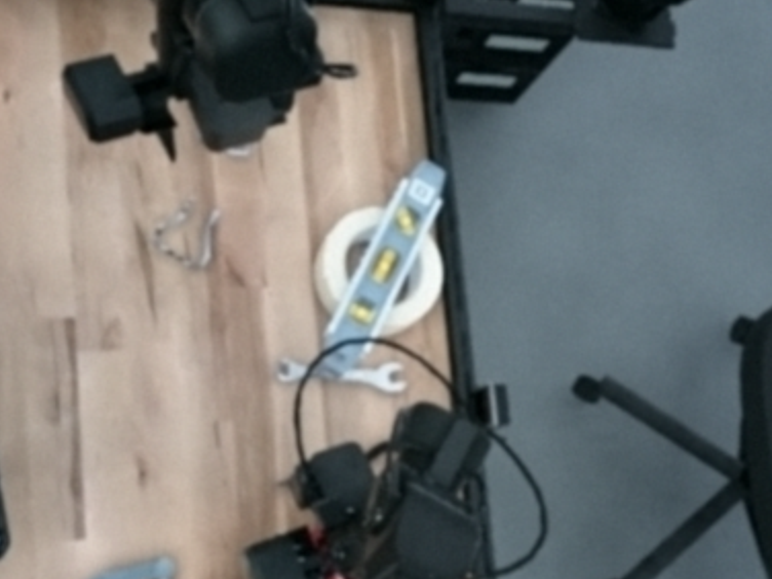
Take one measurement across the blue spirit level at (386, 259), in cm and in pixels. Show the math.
Actual span ~ 4.3 cm
Endpoints: (367, 250), (408, 270)
Span in the image = sqrt((408 - 367)**2 + (270 - 250)**2) = 46 px
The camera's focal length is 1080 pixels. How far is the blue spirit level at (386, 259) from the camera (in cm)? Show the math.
Distance = focal length * actual span / span in the image = 1080 * 4.3 / 46 = 101.0 cm
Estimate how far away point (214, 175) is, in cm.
103.5
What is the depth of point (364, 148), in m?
1.090
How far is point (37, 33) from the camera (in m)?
1.004
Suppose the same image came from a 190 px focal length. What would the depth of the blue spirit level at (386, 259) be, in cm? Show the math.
Distance = focal length * actual span / span in the image = 190 * 4.3 / 46 = 17.8 cm
